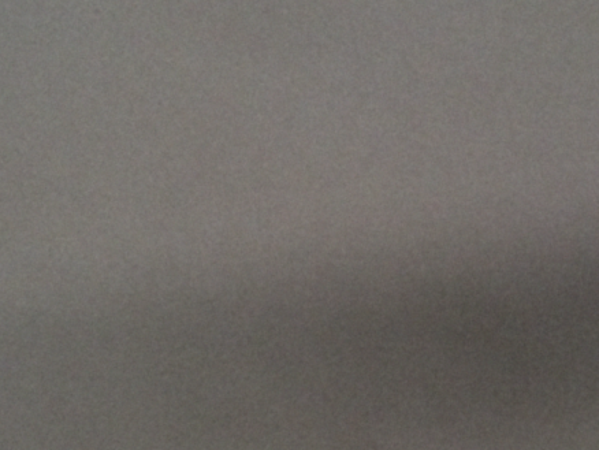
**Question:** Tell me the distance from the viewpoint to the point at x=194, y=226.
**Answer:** 9.6 in

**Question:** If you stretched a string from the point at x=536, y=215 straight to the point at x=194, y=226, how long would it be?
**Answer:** 2.1 in

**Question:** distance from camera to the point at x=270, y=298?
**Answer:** 9.6 in

